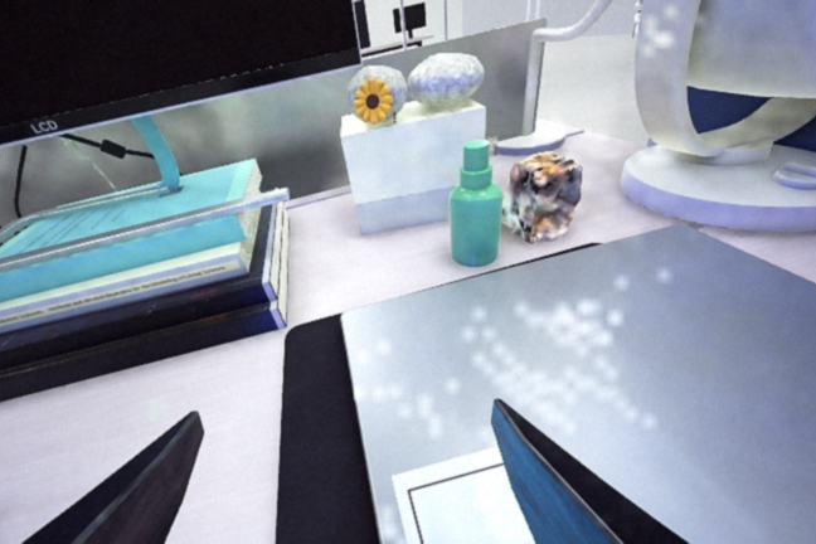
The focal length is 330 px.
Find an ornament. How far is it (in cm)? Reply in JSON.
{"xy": [368, 86], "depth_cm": 30.1}
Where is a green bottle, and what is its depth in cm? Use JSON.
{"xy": [482, 231], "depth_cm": 29.6}
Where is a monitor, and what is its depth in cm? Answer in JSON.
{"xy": [61, 61], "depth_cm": 25.2}
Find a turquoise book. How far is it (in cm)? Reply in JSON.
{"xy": [199, 241], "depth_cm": 29.5}
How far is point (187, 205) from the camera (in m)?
0.334
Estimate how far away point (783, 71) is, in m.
0.236
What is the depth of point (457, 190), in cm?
29.6
